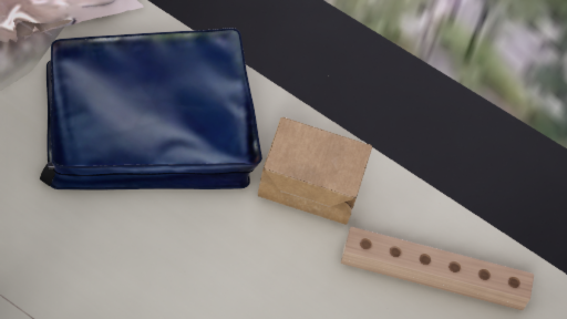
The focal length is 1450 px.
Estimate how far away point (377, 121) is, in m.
2.060
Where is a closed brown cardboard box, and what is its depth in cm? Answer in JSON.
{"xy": [311, 182], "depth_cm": 151.5}
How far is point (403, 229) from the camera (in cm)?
158.0
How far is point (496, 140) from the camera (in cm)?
206.8
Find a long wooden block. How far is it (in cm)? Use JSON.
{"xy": [413, 267], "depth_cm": 152.5}
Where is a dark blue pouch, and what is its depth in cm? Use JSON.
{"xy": [177, 121], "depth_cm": 154.9}
